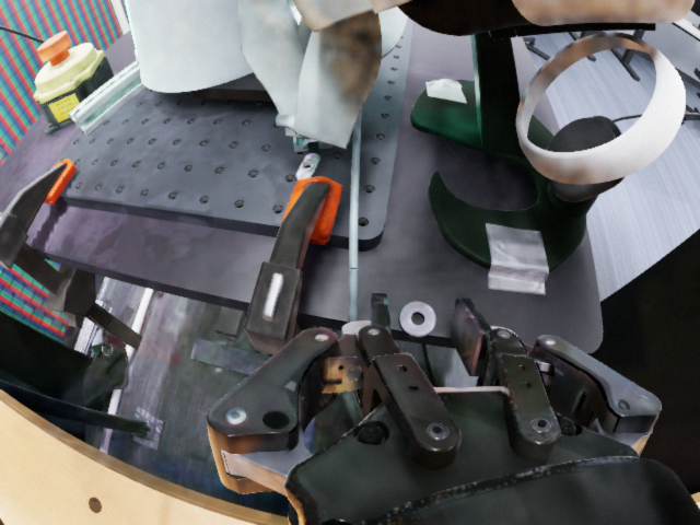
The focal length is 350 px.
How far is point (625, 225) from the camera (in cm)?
127.2
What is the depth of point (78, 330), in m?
1.02
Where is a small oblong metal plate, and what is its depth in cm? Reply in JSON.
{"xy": [300, 174], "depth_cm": 21.3}
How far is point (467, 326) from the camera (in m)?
0.14
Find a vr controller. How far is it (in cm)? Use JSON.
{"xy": [579, 153], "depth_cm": 11.8}
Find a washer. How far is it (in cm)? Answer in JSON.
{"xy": [406, 328], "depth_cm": 17.8}
